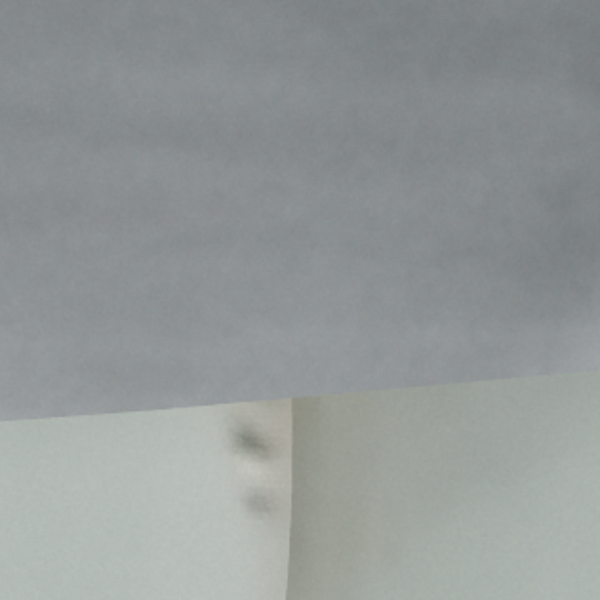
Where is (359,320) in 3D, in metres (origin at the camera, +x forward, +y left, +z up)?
(0.155, -0.008, -0.003)

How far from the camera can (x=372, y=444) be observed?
28.3 centimetres

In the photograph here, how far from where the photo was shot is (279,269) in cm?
14.9

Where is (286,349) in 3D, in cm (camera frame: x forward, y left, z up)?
(15.3, 0.2, -0.7)

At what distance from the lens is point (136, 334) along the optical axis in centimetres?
14.6

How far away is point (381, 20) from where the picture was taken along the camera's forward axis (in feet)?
0.466

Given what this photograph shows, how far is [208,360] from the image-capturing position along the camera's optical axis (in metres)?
0.150

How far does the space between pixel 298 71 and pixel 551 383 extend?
6.75 inches

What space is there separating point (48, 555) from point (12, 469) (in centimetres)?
2.0

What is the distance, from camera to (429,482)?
0.962 ft

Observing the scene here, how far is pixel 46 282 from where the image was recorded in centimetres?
14.1

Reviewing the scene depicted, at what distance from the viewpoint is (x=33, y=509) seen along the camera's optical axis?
20.9 centimetres

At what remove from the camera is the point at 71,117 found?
0.135 metres

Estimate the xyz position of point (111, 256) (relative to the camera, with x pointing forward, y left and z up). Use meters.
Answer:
(0.142, 0.024, 0.005)

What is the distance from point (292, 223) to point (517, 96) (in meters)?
0.033
